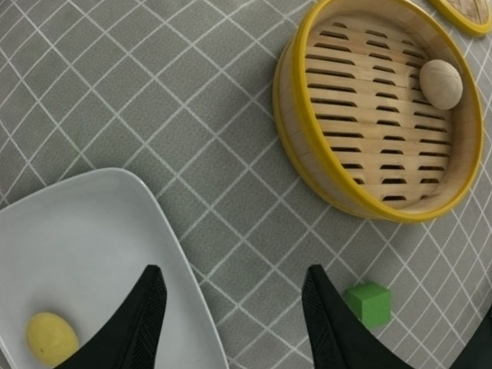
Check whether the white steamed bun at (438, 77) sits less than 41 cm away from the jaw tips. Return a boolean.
True

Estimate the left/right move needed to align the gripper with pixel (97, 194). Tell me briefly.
11.3 cm to the left, roughly.

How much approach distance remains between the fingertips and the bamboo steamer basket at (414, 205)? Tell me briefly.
Roughly 10.3 cm.

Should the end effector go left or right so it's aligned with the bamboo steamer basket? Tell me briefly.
Easy: right.

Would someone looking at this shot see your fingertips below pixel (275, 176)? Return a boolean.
True.

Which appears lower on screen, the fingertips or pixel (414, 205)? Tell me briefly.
The fingertips are lower in the 2D image.

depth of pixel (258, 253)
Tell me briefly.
Depth: 23.6 cm.

